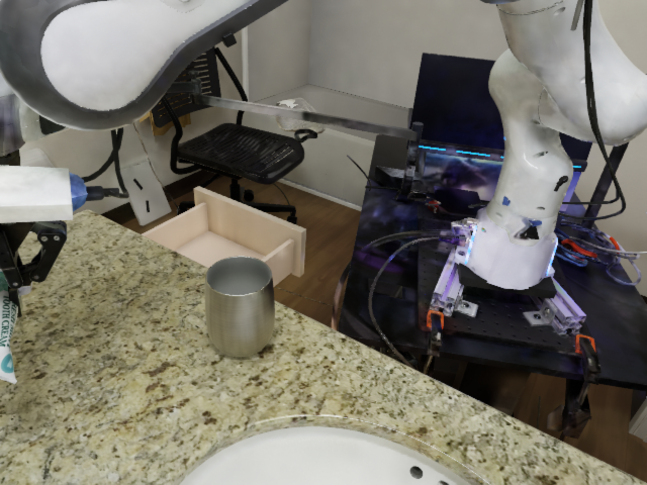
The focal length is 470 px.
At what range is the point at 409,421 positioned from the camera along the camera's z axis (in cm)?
53.5

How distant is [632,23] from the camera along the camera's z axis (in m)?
1.625

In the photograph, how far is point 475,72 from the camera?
113.4 centimetres

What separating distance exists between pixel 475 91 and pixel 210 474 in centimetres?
102.2

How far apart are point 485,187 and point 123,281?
93.2 cm

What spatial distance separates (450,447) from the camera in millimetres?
511

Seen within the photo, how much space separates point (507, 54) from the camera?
29.30 inches

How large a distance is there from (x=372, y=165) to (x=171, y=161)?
1004 mm

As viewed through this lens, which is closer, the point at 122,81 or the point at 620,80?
the point at 122,81

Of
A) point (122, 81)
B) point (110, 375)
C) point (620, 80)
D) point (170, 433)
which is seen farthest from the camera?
point (620, 80)

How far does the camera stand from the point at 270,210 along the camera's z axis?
2.390m

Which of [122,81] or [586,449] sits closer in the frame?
[122,81]

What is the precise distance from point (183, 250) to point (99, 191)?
0.672 m

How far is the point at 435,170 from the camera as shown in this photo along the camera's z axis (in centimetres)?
124.0

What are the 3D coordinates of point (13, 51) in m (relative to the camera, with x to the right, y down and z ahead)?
(-0.181, -0.112, 0.272)

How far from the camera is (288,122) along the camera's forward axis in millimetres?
1433

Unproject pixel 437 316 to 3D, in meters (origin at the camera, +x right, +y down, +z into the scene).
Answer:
(0.202, 0.132, 0.830)
